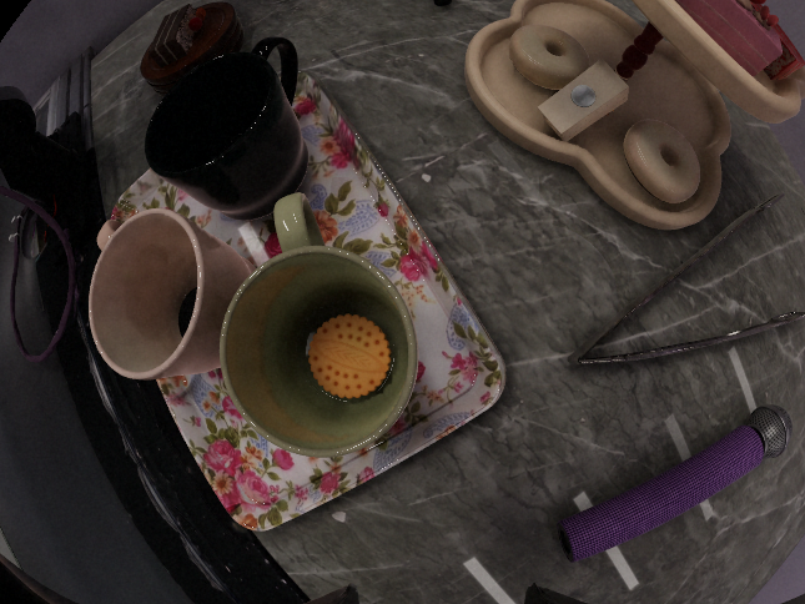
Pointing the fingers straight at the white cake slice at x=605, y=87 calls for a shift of 0.115 m to the right and 0.210 m up.
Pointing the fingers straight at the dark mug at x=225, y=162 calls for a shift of 0.109 m to the left and 0.140 m up.
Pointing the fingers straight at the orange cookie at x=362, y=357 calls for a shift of 0.045 m to the left and 0.029 m up.
